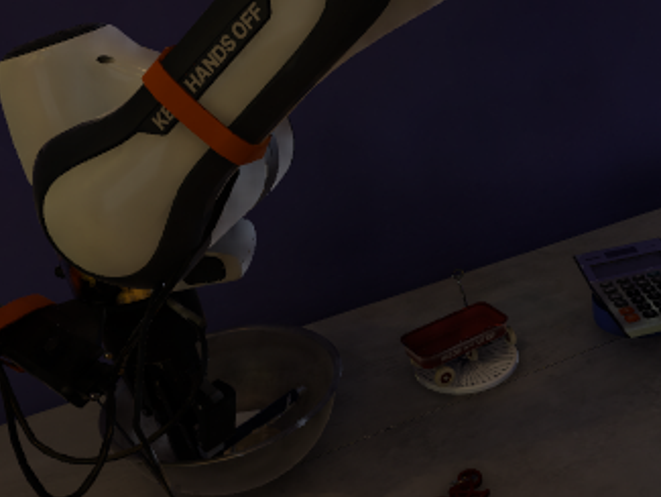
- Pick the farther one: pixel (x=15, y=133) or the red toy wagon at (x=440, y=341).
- The red toy wagon at (x=440, y=341) sits farther back.
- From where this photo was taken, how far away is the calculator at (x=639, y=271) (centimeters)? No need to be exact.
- It's roughly 85 cm from the lens.
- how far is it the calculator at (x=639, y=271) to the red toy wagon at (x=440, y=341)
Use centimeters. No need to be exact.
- Estimated: 23 cm.
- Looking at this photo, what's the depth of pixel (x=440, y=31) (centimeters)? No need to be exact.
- Roughly 91 cm.
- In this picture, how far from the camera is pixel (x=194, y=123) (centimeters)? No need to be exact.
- About 45 cm from the camera.
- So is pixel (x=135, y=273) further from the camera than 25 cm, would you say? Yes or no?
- Yes
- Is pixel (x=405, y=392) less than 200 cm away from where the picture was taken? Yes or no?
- Yes
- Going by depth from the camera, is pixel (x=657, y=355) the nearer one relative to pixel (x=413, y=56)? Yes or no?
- Yes
